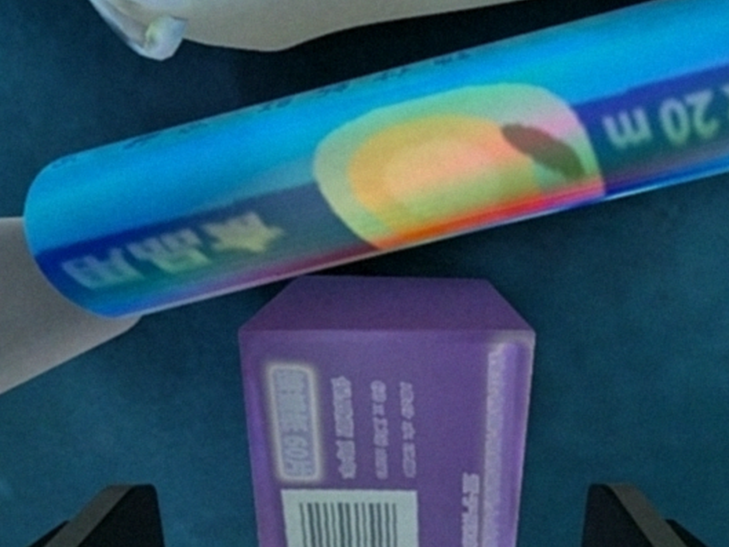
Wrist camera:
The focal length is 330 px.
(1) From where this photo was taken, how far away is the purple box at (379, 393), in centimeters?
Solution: roughly 7.8 centimeters
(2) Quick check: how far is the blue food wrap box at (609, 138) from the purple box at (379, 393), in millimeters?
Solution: roughly 73 millimeters
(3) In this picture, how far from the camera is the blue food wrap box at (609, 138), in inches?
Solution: roughly 2.4 inches
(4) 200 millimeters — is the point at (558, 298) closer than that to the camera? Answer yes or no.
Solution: yes
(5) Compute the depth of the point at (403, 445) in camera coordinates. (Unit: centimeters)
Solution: roughly 8.0 centimeters
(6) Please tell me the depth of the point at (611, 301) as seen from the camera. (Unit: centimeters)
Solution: roughly 11.1 centimeters
